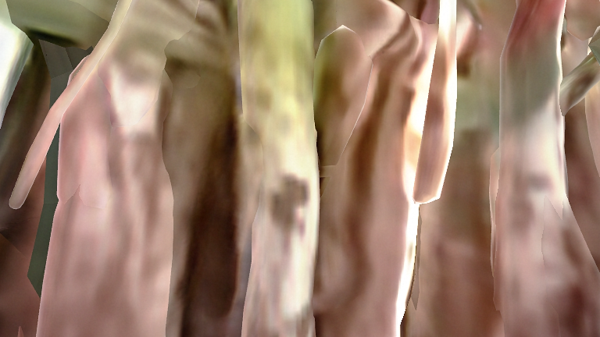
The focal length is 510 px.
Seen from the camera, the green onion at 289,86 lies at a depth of 14.8 centimetres.
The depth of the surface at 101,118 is 15.3 centimetres.
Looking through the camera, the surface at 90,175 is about 14.6 centimetres away.
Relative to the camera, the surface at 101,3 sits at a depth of 16.4 centimetres.
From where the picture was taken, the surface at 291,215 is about 14.4 centimetres away.
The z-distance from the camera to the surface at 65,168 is 14.8 centimetres.
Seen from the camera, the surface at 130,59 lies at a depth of 16.2 centimetres.
